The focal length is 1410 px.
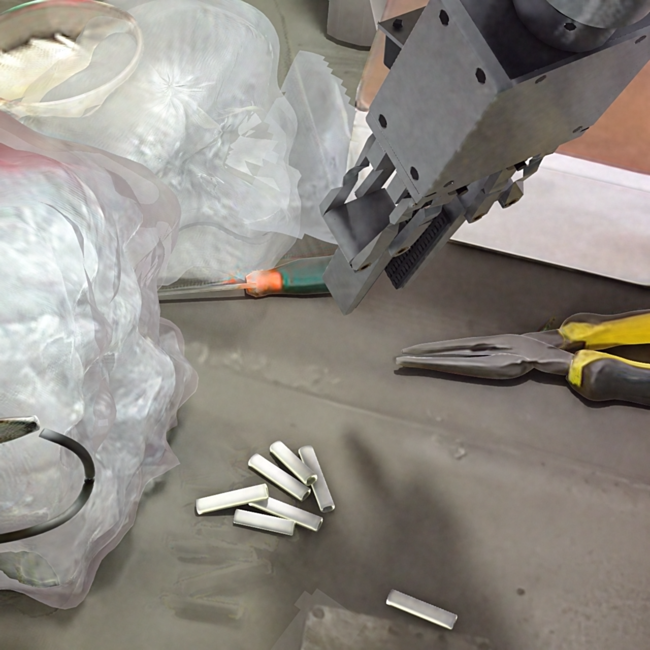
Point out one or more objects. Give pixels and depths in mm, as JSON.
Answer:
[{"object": "loose white sleeve", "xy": [214, 505], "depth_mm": 701}, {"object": "green orange screwdriver", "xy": [294, 274], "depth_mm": 802}, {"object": "yellow black pliers", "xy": [538, 351], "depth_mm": 772}]

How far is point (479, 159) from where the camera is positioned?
0.499 metres

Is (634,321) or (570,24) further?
(634,321)

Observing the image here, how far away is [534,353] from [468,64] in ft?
1.126

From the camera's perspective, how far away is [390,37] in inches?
21.05

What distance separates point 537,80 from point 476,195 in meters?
0.144

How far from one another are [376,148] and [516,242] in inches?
12.55

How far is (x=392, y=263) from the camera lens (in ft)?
2.164

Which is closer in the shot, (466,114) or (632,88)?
(466,114)

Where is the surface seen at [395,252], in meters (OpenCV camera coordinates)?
(0.029, -0.030, 0.576)

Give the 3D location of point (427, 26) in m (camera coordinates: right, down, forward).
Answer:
(0.033, -0.098, 0.461)

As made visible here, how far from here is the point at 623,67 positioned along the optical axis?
48.8cm

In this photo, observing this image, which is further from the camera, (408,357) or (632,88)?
(408,357)

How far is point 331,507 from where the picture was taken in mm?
710

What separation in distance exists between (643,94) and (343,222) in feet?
0.645

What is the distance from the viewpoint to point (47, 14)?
2.945 feet

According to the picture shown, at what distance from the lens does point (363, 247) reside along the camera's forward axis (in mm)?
569

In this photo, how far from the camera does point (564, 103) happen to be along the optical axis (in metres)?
0.491
